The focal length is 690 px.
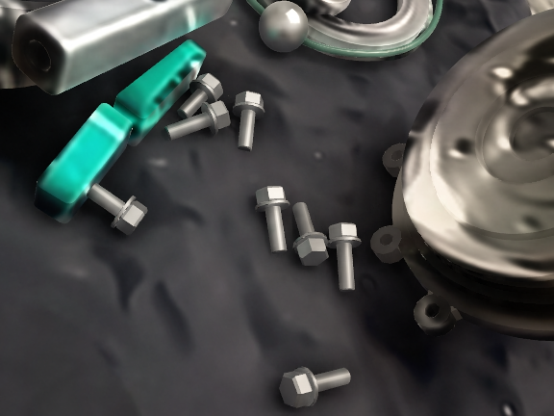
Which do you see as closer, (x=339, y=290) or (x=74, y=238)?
(x=74, y=238)

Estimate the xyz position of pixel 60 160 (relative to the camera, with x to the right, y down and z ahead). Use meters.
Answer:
(-0.079, -0.017, 0.250)

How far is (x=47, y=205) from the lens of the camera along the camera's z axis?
0.250 m

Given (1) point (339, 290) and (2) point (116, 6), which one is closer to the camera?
(2) point (116, 6)

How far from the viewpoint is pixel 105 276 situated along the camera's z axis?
0.250 metres

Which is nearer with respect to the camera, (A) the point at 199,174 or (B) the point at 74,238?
(B) the point at 74,238

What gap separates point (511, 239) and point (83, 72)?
151 millimetres

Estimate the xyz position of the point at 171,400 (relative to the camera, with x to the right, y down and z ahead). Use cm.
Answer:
(-3.6, 6.5, 23.3)

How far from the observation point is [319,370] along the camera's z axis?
0.260m

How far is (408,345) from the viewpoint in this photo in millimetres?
278

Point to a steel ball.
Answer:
(288,26)

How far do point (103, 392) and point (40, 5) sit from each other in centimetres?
12.8

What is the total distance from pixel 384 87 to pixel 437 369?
0.468 ft

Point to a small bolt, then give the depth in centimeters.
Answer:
[124,214], 25.3 centimeters

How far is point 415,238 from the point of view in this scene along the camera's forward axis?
0.272 meters

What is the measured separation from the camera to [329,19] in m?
0.341

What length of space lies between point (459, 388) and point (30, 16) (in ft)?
0.682

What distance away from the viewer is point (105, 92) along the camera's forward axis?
29.0 cm

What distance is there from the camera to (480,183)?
9.75 inches
